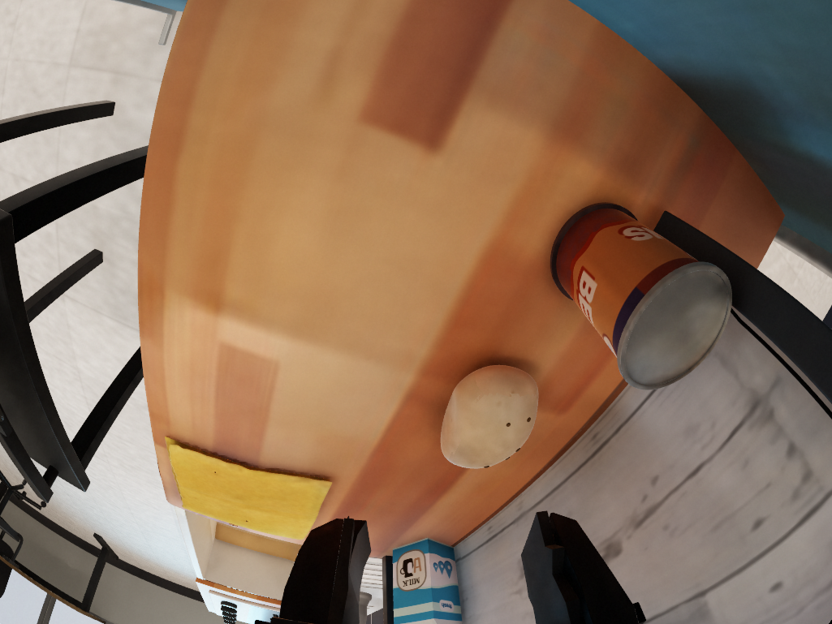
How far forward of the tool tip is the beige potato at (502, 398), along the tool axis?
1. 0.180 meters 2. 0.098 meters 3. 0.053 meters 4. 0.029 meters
3.
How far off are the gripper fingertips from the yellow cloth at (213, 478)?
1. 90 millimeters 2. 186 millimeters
2.
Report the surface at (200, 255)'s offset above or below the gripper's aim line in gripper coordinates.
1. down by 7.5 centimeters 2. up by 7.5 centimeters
2.
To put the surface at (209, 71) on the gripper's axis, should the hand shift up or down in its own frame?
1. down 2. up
2.
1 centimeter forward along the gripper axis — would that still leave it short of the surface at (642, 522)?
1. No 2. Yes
2.
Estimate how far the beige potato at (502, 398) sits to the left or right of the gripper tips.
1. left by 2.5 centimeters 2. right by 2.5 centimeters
2.
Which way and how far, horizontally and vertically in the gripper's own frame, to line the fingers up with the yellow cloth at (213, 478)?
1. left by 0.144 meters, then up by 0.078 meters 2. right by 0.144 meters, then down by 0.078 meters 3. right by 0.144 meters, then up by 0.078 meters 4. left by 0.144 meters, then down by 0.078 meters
4.
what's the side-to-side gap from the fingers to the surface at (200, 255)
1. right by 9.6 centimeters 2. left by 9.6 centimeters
2.
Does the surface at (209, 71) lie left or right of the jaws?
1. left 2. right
1.
